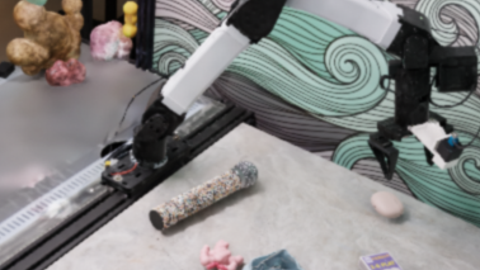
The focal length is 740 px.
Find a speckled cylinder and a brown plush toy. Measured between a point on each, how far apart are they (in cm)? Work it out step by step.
Speckled cylinder: pixel (159, 217), depth: about 124.2 cm
Brown plush toy: pixel (41, 34), depth: about 157.2 cm
Difference across the image: about 46.0 cm
Depth difference = 157.2 - 124.2 = 33.0 cm
Straight-line distance = sqrt(difference across the image^2 + depth difference^2) = sqrt(46.0^2 + 33.0^2) = 56.6 cm
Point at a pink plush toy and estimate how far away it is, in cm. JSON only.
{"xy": [116, 43], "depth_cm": 170.0}
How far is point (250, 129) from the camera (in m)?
1.548
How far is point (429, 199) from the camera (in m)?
1.459
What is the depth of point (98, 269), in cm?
117.7
